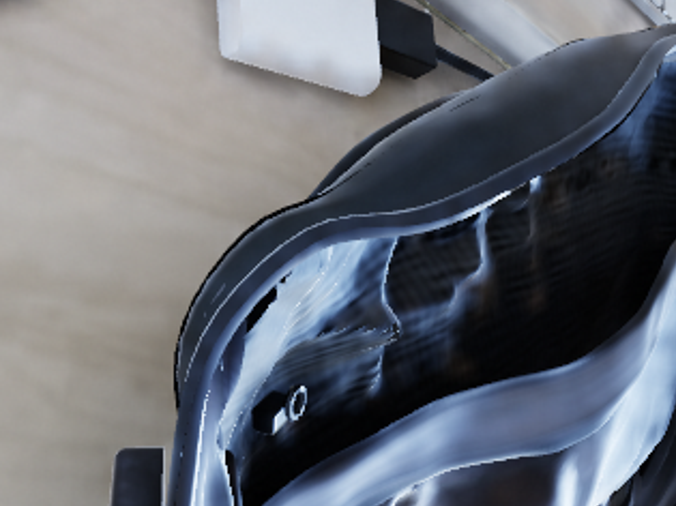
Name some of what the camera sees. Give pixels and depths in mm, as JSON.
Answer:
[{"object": "black video cable", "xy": [395, 24], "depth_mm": 228}]

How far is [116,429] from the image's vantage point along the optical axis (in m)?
0.14

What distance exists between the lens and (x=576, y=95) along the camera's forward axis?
0.365ft

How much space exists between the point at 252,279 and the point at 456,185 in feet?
0.10

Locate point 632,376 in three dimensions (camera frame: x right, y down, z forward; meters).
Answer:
(0.062, 0.028, 0.163)

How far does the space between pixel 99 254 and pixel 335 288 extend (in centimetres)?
6.2

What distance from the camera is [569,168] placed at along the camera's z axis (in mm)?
196

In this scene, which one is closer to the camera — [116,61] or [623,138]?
[116,61]

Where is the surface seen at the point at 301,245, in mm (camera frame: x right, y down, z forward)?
(-5, -1, 75)

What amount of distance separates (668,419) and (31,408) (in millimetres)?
212

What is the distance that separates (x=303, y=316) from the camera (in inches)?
4.27

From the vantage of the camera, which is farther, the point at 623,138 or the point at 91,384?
the point at 623,138

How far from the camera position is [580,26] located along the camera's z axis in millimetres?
297

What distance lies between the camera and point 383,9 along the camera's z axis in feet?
0.74

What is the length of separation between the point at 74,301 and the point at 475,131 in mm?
90

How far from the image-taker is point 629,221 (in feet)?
0.76

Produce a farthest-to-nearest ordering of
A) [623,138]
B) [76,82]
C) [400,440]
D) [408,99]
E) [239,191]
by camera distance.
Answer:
[408,99] → [623,138] → [239,191] → [76,82] → [400,440]

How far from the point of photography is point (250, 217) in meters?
0.18
